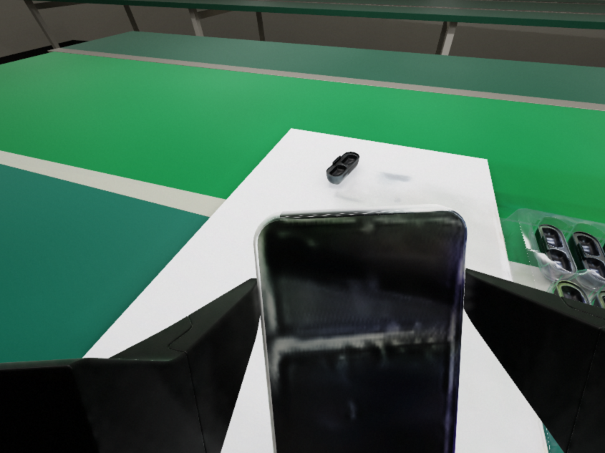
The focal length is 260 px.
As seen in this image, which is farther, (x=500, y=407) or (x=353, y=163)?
(x=353, y=163)

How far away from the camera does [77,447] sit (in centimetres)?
3.9

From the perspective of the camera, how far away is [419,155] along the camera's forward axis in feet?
1.255

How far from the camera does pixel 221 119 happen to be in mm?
529

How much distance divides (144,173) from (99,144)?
144mm

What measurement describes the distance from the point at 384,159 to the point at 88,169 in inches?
17.56

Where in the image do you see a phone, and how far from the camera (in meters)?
(321,313), 0.101 meters

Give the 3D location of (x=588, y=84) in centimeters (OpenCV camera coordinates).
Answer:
(71.9, -35.7, 58.2)

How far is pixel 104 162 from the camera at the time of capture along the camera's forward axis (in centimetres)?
43.8

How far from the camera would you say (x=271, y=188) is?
0.348 meters

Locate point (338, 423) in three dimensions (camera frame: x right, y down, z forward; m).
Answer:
(0.016, 0.081, 0.111)

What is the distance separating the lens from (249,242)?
11.32 inches

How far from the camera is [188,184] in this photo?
0.386 m

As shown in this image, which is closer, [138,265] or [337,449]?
[337,449]

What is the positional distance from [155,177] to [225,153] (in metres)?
0.106

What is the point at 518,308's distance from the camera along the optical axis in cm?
7.3

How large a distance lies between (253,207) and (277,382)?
0.237 m

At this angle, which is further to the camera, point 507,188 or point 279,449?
point 507,188

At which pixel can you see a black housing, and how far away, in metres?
(350, 162), 0.363 metres
